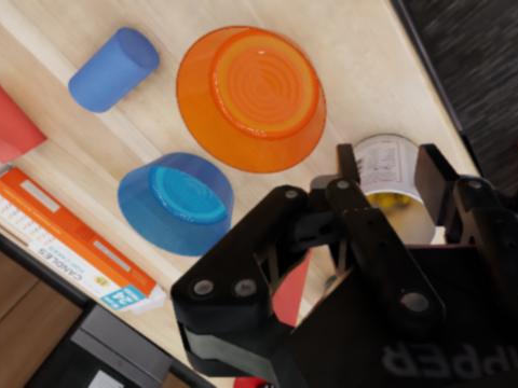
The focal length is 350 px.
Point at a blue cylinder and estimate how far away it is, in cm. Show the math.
Position in the image: (111, 71)
Edges: (80, 105), (147, 38)
Size in the image = sqrt((147 - 80)^2 + (105 - 38)^2) = 95 px
True size: about 8.3 cm
Distance from the camera = focal length * true size / size in the image = 350 * 8.3 / 95 = 30.6 cm
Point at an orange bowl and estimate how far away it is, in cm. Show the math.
Position in the image: (264, 80)
Edges: (177, 99), (325, 99)
Size in the image = 325 - 177 = 148 px
True size: about 12.1 cm
Distance from the camera = focal length * true size / size in the image = 350 * 12.1 / 148 = 28.6 cm
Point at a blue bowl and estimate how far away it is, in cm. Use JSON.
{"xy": [195, 213], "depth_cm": 41.7}
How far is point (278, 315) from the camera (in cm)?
29.7
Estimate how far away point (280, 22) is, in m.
0.278
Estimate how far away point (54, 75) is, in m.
0.341
